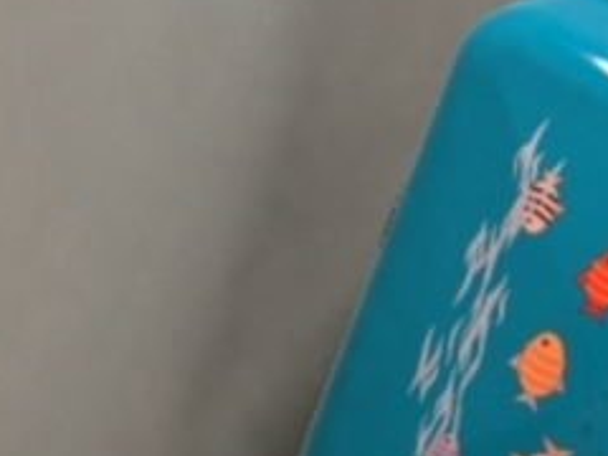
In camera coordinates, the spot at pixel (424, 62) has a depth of 4.7 m.
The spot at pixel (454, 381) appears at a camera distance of 4.4 m.
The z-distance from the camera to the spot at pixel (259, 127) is 4.4 m.
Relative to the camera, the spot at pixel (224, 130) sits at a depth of 4.4 m.
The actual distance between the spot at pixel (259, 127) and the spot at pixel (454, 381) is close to 0.2 m.
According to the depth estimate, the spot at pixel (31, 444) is 4.3 m from the camera.
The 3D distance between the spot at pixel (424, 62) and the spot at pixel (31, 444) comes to 0.5 m.
